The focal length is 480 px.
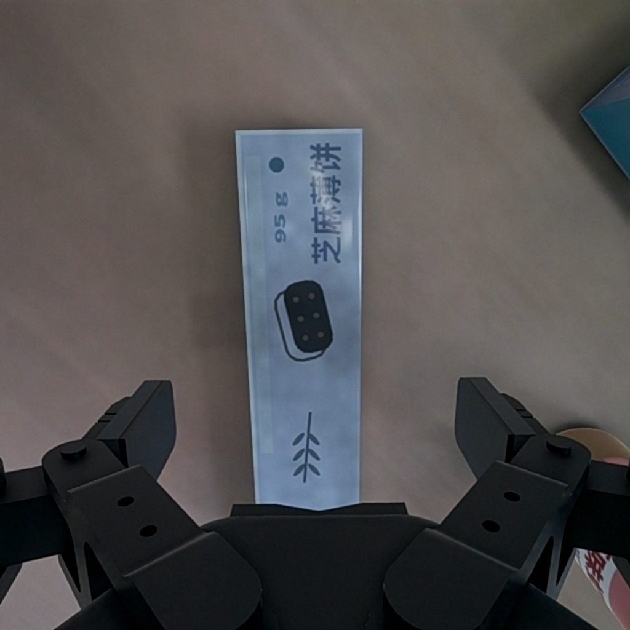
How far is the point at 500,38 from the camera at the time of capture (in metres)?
0.202

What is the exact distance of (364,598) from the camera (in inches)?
2.60

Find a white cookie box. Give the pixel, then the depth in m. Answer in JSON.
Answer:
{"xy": [279, 246], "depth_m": 0.176}

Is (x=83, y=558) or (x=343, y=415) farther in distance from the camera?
(x=343, y=415)

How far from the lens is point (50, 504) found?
0.313ft

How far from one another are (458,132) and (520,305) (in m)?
0.086

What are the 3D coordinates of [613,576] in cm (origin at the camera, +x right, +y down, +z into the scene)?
(11.1, 9.7, 18.1)

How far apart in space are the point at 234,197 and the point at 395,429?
0.456 ft

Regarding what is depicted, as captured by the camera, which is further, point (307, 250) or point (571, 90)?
point (571, 90)

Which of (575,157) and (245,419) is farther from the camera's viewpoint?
(245,419)

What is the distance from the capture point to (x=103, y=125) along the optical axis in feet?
0.689

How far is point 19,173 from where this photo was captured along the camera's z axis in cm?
21.5

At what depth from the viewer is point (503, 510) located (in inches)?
2.93

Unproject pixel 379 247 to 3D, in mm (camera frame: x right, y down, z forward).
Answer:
(30, -32, 225)

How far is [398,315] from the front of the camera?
233 mm

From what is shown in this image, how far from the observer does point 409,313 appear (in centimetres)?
23.3

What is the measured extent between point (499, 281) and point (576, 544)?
0.486 ft

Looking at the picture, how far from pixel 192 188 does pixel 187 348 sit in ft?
0.249
